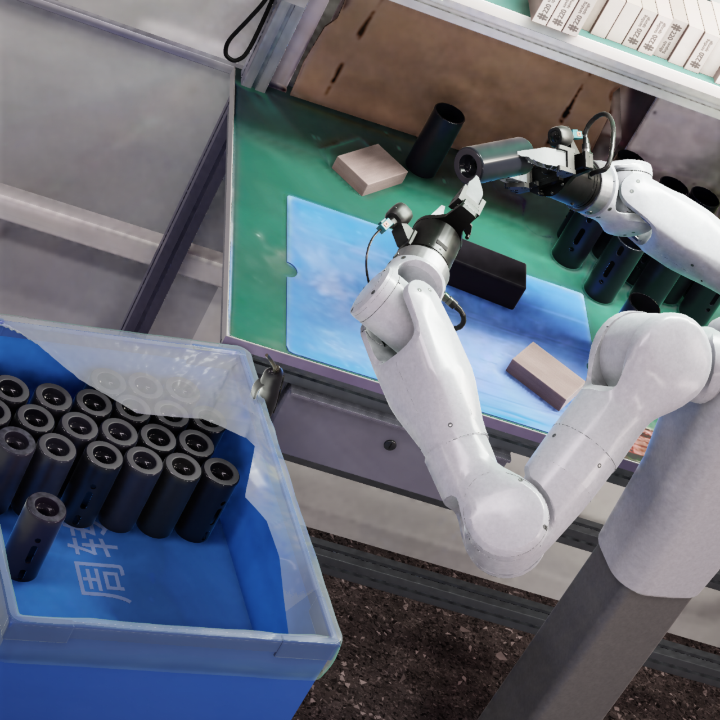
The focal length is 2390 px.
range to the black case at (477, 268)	348 centimeters.
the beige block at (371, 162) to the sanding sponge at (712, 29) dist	55 centimeters.
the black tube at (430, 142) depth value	366 centimeters.
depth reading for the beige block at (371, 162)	362 centimeters.
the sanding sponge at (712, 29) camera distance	343 centimeters.
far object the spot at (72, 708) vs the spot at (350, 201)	The spot at (350, 201).
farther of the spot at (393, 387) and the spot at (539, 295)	The spot at (539, 295).
